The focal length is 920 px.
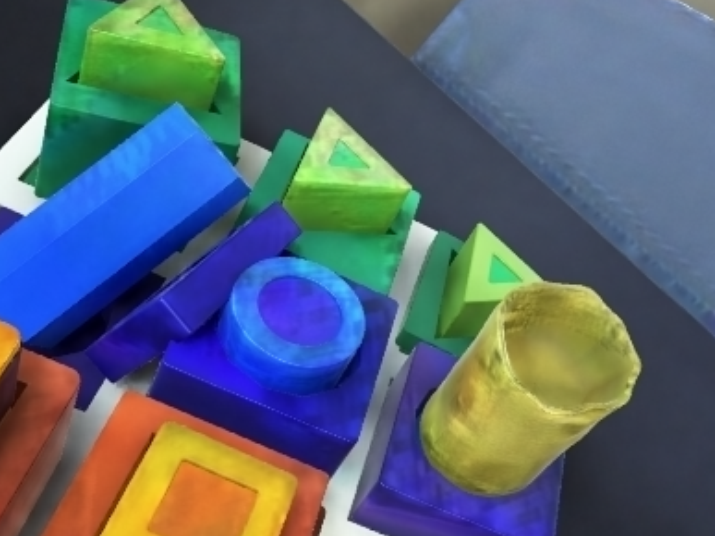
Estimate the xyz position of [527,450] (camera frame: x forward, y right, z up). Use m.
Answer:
(0.243, 0.046, -0.049)

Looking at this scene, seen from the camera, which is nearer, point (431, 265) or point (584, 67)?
point (431, 265)

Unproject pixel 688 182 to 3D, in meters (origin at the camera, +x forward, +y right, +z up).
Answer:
(0.488, 0.181, 0.047)

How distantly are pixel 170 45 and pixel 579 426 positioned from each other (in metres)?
0.16

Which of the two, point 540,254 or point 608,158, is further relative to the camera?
point 608,158

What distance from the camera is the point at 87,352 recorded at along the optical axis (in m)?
0.27

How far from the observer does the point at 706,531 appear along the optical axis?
1.106 ft

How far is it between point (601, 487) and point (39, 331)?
20.0 cm

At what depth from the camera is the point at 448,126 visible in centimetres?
44.1

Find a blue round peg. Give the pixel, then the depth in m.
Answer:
(303, 326), 0.252 m

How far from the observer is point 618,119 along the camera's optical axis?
0.49 meters

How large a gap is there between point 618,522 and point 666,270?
0.21 m

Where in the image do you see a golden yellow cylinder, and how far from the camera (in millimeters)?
(516, 366), 254 millimeters

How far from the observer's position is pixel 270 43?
0.43 metres

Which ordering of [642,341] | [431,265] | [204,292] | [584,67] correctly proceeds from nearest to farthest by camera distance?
[204,292] → [431,265] → [642,341] → [584,67]

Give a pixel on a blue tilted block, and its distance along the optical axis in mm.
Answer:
(169, 198), 262 mm

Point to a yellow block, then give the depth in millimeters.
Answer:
(193,533), 205 millimeters

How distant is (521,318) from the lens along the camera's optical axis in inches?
10.05

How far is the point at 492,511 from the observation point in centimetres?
26.1

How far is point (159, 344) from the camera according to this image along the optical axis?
0.25 metres

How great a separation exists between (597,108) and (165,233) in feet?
0.99
